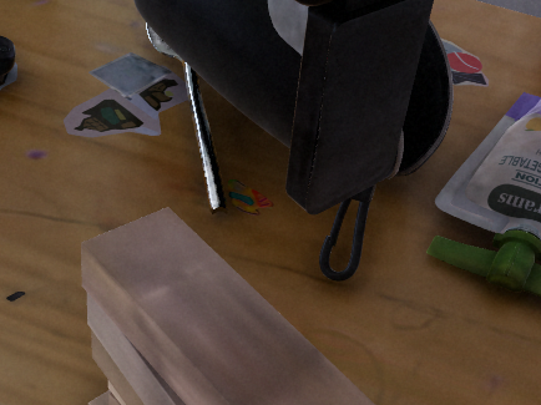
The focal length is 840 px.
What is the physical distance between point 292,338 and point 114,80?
259 millimetres

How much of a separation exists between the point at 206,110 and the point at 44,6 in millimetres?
122

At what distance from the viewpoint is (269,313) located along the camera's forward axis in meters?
0.183

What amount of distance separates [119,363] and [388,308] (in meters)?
0.140

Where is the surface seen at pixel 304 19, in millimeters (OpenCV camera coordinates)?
(5, -28, 131)

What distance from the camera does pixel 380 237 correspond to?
0.345 m

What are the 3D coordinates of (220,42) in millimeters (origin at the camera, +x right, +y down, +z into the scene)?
(-20, -63, 339)

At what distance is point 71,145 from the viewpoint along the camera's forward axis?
365 millimetres

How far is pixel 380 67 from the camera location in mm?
136

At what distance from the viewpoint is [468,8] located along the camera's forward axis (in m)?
0.524

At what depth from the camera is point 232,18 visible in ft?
1.088

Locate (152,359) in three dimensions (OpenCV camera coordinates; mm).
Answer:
(-26, 35, 184)

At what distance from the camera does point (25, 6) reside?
0.452 metres

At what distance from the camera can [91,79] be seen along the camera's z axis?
40.7 cm

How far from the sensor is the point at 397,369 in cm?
29.2
